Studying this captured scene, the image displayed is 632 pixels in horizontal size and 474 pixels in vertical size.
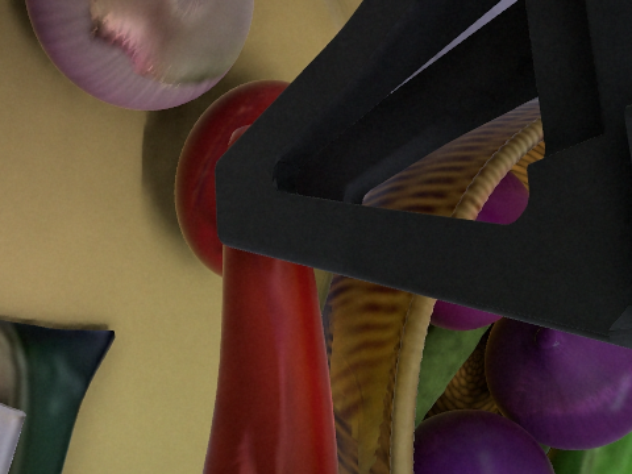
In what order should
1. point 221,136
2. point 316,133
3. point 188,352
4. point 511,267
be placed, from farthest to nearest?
1. point 188,352
2. point 221,136
3. point 316,133
4. point 511,267

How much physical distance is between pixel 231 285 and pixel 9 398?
17.5cm

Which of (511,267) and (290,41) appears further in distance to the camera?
(290,41)

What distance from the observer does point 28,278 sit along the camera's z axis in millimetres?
309

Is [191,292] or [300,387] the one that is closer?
[300,387]

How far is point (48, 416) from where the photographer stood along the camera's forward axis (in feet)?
0.997

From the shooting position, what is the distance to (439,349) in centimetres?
39.9

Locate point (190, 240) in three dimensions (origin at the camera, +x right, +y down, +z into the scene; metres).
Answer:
(-0.044, 0.001, 0.312)

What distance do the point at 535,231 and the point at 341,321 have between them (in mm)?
262

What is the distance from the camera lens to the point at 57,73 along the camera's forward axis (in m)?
0.307

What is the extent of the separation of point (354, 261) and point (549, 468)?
0.304m

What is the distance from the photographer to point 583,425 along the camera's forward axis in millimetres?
395

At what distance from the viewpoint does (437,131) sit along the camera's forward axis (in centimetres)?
14.7

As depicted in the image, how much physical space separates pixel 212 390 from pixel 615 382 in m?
0.172

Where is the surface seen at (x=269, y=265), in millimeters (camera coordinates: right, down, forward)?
(-7, 5, 144)

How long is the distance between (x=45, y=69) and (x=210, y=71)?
6.1cm

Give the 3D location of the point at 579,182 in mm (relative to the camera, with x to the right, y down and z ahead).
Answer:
(27, -5, 92)

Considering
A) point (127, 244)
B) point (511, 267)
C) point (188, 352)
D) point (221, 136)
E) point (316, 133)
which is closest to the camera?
point (511, 267)

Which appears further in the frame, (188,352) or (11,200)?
(188,352)

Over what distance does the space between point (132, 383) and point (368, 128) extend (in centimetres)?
21.6

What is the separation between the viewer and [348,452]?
0.350 m

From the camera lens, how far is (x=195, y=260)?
1.149 feet

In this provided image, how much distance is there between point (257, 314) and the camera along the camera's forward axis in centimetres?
14.0
